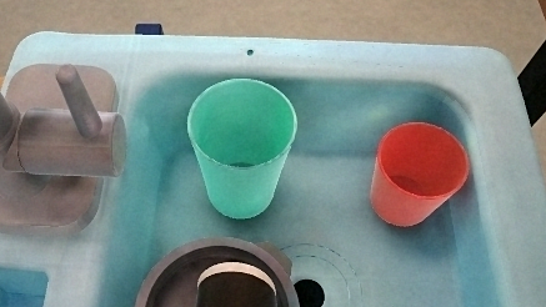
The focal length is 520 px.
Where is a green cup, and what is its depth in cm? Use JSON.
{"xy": [263, 121], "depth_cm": 26.7}
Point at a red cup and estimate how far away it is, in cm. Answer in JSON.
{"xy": [404, 169], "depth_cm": 29.3}
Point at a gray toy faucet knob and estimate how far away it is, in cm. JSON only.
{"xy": [63, 150], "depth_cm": 19.1}
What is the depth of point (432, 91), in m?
0.270
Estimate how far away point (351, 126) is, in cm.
29.4
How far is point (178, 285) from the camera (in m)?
0.224
